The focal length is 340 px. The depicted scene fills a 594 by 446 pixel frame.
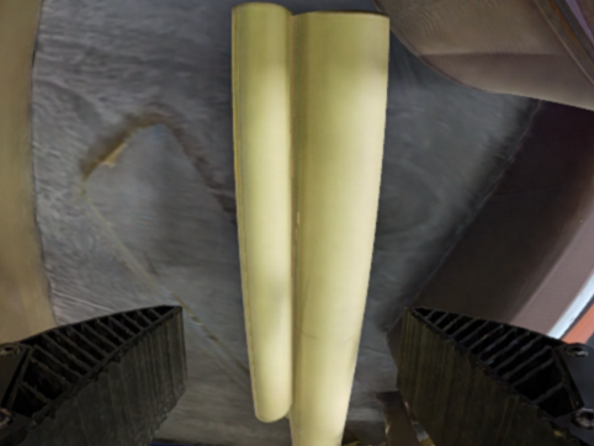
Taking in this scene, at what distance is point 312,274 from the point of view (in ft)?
0.35

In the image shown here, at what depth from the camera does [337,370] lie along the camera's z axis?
0.12 meters

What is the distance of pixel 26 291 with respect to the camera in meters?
0.13

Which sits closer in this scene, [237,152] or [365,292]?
[237,152]

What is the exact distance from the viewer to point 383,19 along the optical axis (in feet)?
0.26

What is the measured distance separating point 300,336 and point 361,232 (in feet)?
0.15

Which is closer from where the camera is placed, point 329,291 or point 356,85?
point 356,85

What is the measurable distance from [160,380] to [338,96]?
0.277 feet

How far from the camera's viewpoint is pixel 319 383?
12.5 cm

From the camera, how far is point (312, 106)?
0.284ft

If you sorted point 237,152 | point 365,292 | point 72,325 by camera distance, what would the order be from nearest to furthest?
point 72,325 < point 237,152 < point 365,292

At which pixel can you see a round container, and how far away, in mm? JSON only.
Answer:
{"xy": [473, 14], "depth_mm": 55}

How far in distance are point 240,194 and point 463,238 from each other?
9.3cm

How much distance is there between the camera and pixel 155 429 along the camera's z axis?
6.6 centimetres

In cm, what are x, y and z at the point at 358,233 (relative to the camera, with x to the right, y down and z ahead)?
(1.8, 0.3, 10.0)

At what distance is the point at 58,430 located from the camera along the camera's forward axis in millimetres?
33

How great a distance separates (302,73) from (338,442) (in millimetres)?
169

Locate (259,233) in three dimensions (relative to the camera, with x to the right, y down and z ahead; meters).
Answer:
(-0.011, 0.003, 0.099)
